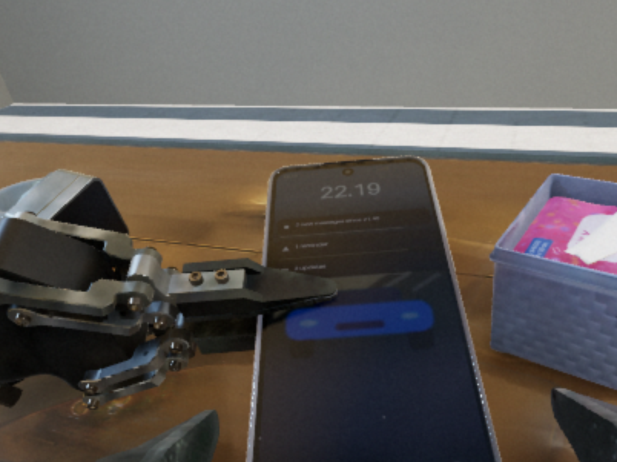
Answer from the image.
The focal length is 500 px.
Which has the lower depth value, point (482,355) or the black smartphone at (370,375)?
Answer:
The black smartphone at (370,375).
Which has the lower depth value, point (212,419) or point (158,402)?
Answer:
Point (212,419).
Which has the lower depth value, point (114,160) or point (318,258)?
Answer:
Point (318,258).
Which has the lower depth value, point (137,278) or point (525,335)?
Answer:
Point (137,278).
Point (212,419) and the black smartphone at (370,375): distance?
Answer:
Approx. 6.5 cm.
